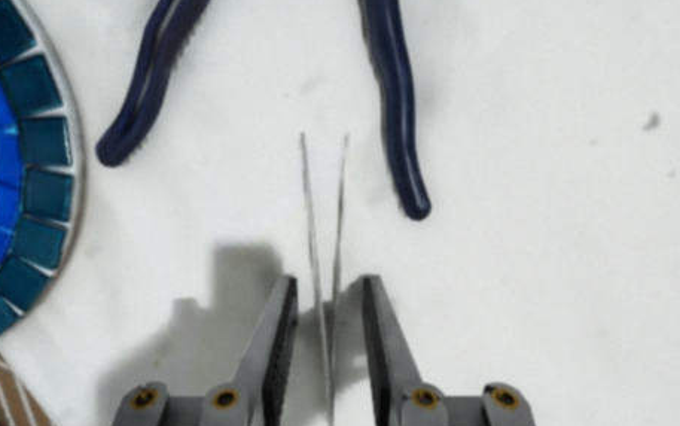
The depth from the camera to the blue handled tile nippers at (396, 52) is 135mm.
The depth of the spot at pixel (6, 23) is 134mm.
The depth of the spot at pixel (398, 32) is 134mm.
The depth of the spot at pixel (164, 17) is 130mm.
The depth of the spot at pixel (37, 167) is 143mm.
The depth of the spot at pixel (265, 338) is 111mm.
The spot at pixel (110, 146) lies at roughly 139mm from the camera.
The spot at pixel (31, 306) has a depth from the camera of 151mm.
